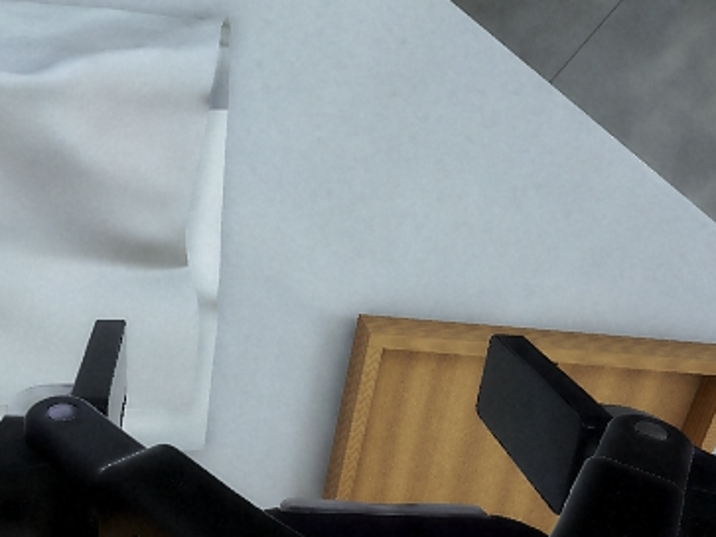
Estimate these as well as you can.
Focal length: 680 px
(1) Check whether the distance from the camera to the point at (563, 247) exceeds 40 inches.
Solution: no
(2) Check whether the distance from the camera to the wooden tray wall at (470, 334) exceeds 10 inches.
Solution: yes
(3) Check whether the distance from the camera to the point at (679, 81) exceeds 20 inches.
Solution: yes
(4) Check whether the distance from the camera to the point at (707, 222) exceeds 29 inches.
Solution: no
